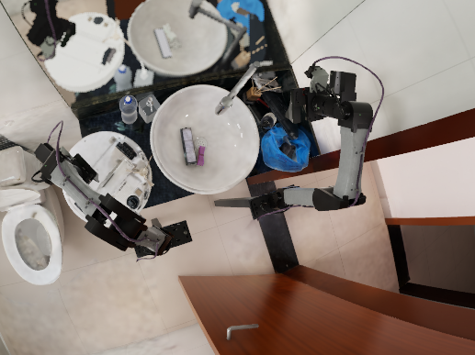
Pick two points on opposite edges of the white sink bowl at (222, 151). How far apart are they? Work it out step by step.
True size ≈ 41.9 cm
Edge pixels: (165, 100), (244, 178)
Size in pixels = √((244 − 165)² + (178 − 100)²) = 111 px
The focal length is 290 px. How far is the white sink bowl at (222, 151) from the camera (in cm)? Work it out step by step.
Distance from the camera = focal length × true size / size in pixels = 290 × 41.9 / 111 = 109.5 cm
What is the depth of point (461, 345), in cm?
64.3
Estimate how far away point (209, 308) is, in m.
1.197
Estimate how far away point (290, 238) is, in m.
2.147
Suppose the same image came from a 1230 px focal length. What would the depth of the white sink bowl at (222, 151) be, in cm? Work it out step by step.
Distance from the camera = focal length × true size / size in pixels = 1230 × 41.9 / 111 = 464.3 cm
